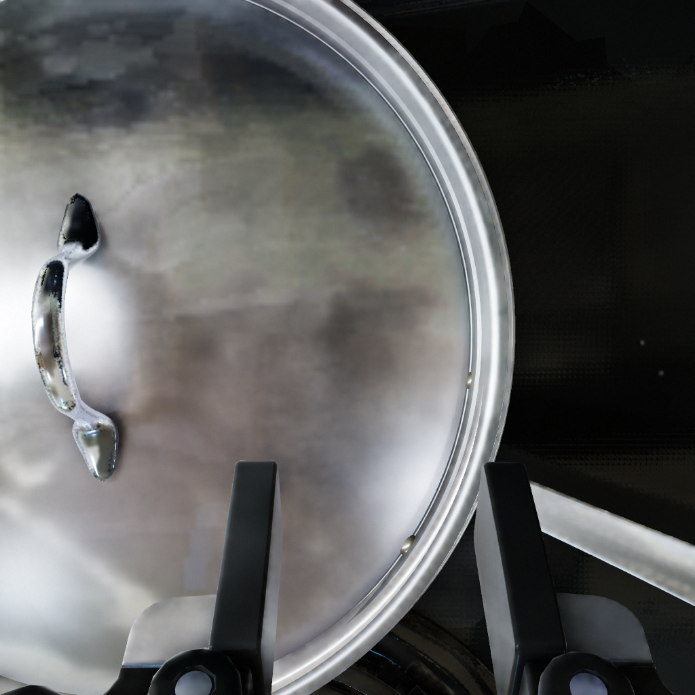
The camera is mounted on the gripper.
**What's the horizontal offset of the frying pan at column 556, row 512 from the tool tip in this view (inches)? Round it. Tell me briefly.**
From here, 3 inches to the right.

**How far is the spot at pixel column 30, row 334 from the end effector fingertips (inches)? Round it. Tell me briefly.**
8 inches, roughly.

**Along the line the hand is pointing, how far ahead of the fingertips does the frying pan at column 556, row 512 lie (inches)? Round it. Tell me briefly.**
Around 4 inches to go.

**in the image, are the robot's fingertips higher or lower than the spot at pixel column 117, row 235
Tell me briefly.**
The robot's fingertips are lower in the image.

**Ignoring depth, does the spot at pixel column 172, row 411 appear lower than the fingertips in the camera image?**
No.

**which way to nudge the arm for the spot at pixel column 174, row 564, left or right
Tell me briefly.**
Should be left.

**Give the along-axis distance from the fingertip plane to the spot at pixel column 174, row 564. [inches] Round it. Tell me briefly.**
About 4 inches along the axis.

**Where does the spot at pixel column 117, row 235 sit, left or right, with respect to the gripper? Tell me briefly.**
I'd say left.

